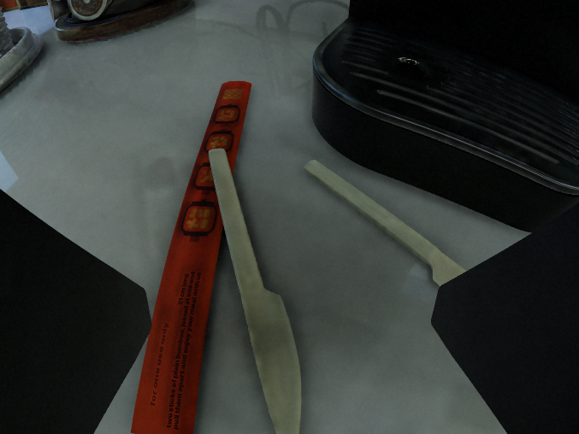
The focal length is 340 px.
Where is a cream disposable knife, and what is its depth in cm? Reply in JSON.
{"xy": [286, 390], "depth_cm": 11.1}
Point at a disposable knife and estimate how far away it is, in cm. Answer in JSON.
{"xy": [401, 232], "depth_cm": 15.1}
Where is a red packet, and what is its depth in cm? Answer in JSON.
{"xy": [175, 387], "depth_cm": 10.9}
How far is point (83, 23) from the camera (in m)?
0.314
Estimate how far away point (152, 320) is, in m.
0.127
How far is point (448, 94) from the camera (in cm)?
16.4
